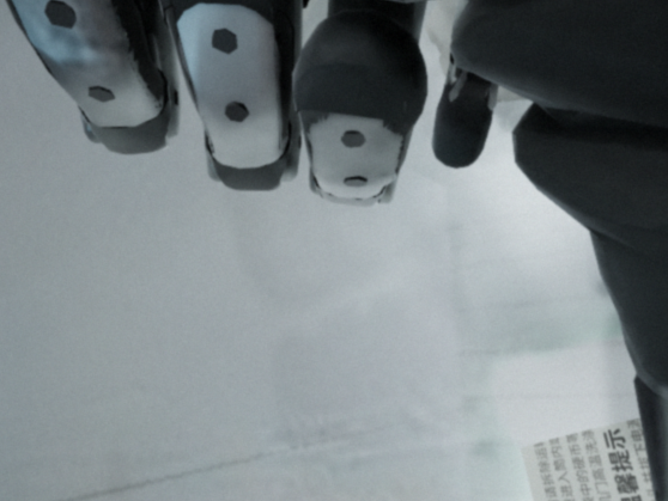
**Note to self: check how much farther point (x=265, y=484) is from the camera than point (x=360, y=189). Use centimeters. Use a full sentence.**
The distance from the camera to point (x=265, y=484) minus the distance to point (x=360, y=189) comes out to 18.7 cm.

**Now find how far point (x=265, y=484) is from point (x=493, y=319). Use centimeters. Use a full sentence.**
The vector from point (x=493, y=319) to point (x=265, y=484) has a length of 12.3 cm.

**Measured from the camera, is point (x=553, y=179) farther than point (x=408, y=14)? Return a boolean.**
False

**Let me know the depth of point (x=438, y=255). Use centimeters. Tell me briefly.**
Measured from the camera, point (x=438, y=255) is 23.3 cm away.

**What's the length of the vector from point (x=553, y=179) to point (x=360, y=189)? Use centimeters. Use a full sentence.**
The vector from point (x=553, y=179) to point (x=360, y=189) has a length of 4.4 cm.

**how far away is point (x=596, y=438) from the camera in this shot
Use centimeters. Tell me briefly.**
The camera is separated from point (x=596, y=438) by 19.6 cm.

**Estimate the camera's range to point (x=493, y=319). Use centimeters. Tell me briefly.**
Measured from the camera, point (x=493, y=319) is 21.9 cm away.

